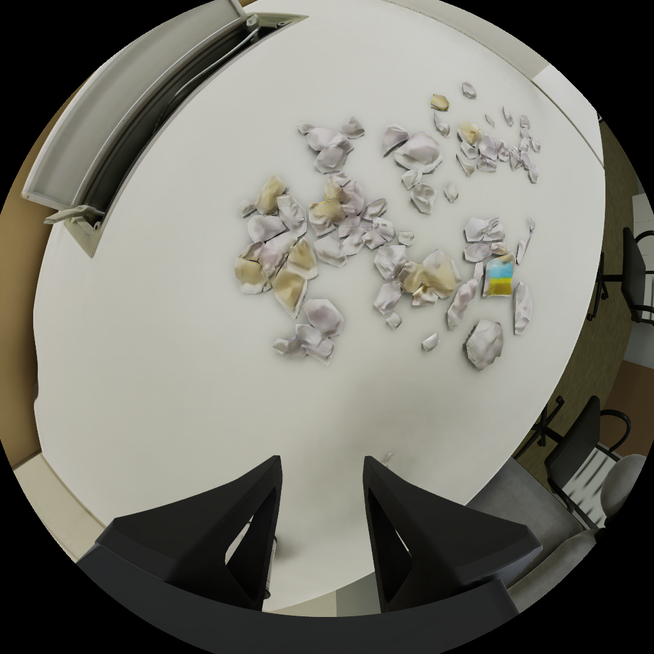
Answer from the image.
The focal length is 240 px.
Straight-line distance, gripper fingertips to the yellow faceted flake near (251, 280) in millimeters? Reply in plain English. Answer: The yellow faceted flake near (251, 280) is 155 millimeters away.
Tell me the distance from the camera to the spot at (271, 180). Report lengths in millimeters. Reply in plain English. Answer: That's 176 millimeters.
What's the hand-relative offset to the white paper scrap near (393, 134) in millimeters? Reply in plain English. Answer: Approximately 65 millimeters to the right, 232 millimeters up and 105 millimeters forward.
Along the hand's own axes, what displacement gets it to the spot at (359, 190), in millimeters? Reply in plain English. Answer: In the end effector's own frame, reaching the spot at (359, 190) takes a move of 30 millimeters to the right, 167 millimeters up and 111 millimeters forward.
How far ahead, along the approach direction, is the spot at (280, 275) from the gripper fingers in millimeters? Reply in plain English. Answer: About 111 millimeters.
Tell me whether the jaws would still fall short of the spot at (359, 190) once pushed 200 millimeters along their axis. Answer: Nope
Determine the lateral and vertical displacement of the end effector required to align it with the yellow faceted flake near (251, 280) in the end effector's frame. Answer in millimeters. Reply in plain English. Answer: The alignment correction needed for the yellow faceted flake near (251, 280) in gripper coordinates is 62 millimeters to the left and 87 millimeters up.
